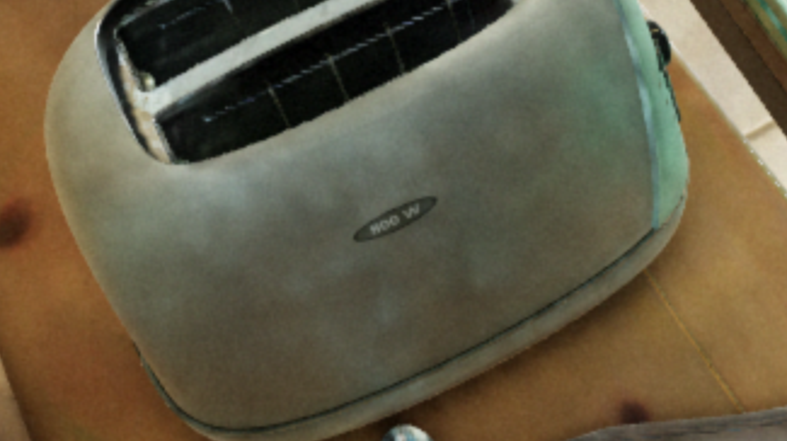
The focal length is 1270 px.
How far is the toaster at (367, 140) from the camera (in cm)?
50.5
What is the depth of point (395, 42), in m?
0.521
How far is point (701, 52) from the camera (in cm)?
179.4
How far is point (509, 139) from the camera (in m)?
0.493
